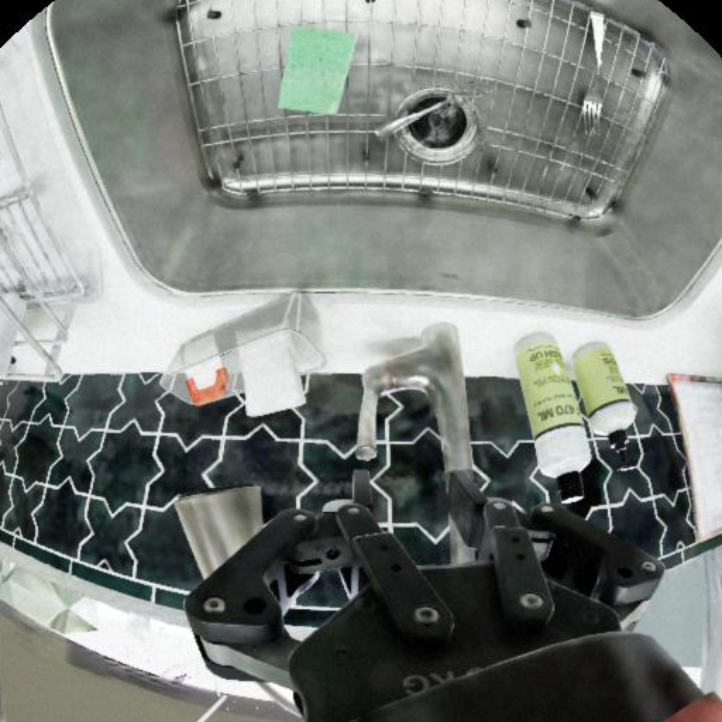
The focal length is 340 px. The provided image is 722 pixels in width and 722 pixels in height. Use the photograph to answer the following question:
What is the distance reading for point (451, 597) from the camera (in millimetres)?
70

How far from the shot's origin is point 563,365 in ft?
1.204

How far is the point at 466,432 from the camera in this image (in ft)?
1.078

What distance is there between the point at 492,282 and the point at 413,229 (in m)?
0.131

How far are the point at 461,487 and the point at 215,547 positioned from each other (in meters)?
0.115

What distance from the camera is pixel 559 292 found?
40.0cm

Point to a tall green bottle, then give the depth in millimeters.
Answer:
(550, 405), 340 millimeters

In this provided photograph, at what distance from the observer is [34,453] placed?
15.01 inches

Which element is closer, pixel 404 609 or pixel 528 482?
pixel 404 609

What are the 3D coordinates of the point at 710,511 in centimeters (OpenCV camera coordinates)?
(61.0, 23.4, 32.9)

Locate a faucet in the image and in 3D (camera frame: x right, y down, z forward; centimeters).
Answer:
(440, 346), at (8.9, -1.7, 37.8)

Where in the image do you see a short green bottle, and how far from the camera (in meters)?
(590, 358), 0.394 meters

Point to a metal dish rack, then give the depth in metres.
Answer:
(13, 261), 0.177 metres

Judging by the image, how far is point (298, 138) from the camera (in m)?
0.424

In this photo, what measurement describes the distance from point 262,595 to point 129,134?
1.402 feet

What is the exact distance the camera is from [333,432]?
43.0 centimetres

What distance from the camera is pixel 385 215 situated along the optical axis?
460 mm

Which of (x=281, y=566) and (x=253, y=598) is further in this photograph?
(x=281, y=566)

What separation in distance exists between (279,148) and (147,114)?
0.205 meters

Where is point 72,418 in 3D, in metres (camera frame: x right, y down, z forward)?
(-0.481, 0.081, 0.425)

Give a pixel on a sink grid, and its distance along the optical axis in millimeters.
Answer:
[219, 185], 452 millimeters

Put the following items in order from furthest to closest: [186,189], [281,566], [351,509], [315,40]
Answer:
[186,189]
[315,40]
[351,509]
[281,566]
